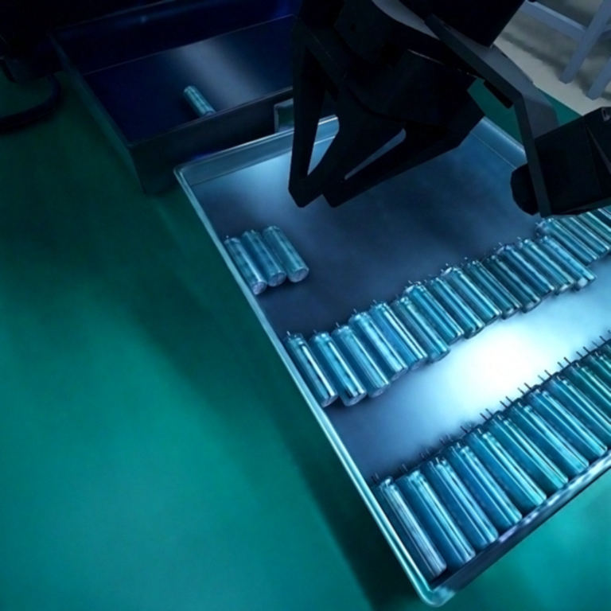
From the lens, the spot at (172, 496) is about 7.4 inches away.
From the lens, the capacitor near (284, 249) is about 9.8 inches away.
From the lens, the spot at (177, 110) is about 13.6 inches away.
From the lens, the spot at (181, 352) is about 9.0 inches away.
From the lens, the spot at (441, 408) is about 8.4 inches away.
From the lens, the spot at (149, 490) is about 7.5 inches away.
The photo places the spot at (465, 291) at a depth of 9.4 inches.
